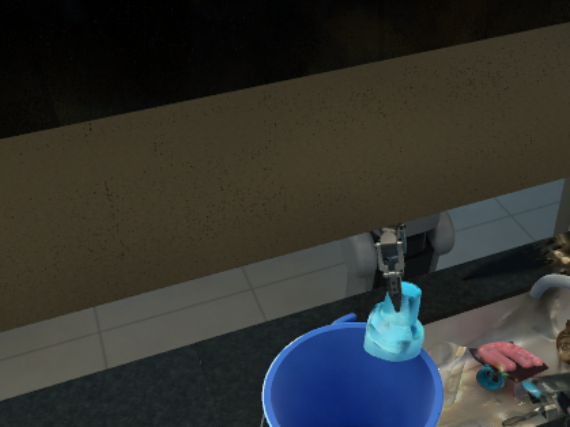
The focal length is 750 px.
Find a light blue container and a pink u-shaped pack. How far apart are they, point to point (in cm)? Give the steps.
Light blue container: pixel (385, 329), depth: about 114.8 cm
Pink u-shaped pack: pixel (512, 359), depth: about 168.3 cm
Difference in the image plane: about 34.6 cm
Depth difference = 168.3 - 114.8 = 53.5 cm
Distance = sqrt(difference in the image plane^2 + depth difference^2) = sqrt(34.6^2 + 53.5^2) = 63.7 cm
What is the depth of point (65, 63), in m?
0.83
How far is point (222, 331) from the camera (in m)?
2.83
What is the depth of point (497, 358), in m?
1.66
